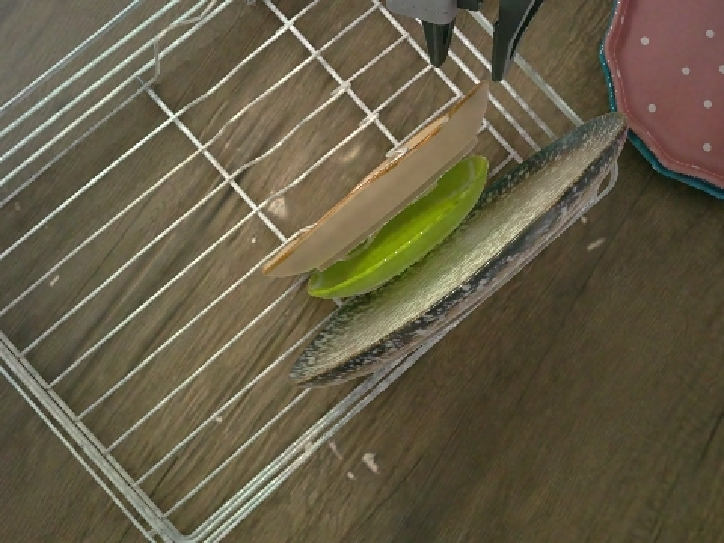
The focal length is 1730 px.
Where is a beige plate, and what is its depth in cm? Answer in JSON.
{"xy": [392, 189], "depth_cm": 107.0}
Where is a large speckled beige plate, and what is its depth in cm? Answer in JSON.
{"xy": [415, 293], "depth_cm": 115.3}
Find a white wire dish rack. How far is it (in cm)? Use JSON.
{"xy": [8, 355], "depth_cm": 115.3}
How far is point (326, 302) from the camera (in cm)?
124.6
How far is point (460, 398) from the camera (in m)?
1.244
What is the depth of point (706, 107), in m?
1.291
